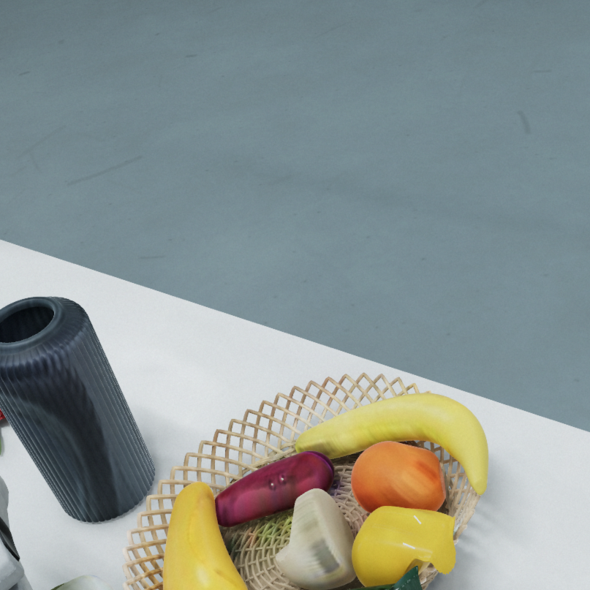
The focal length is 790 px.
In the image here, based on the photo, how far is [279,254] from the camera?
2.399 meters

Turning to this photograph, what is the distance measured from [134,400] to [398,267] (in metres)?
1.470

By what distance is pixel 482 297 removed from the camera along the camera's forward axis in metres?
2.065

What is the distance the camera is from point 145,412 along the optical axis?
0.839m

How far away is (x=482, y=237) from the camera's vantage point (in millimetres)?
2281

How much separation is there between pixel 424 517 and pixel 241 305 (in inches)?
65.91

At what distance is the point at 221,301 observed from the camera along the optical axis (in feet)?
7.415

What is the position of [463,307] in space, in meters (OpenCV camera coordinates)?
(0.439, 0.033, 2.048)

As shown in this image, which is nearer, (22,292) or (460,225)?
(22,292)

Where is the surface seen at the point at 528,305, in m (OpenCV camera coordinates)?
(0.600, 0.028, 2.006)

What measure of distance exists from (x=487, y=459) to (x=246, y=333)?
1.272 feet

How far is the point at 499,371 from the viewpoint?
6.036 feet

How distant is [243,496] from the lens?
0.668 m

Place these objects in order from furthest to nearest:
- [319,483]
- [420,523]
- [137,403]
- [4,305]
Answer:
[4,305] > [137,403] > [319,483] > [420,523]

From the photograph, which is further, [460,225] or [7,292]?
[460,225]

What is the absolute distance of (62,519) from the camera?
2.435ft

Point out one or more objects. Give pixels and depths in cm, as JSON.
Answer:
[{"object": "yellow elongated produce", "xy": [189, 574], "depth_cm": 59.4}, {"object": "purple-red elongated produce", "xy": [278, 479], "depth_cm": 67.2}, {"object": "dark grey ribbed vase", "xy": [106, 460], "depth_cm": 69.0}, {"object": "yellow banana", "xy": [441, 417], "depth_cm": 63.2}]

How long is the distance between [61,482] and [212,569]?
179 mm
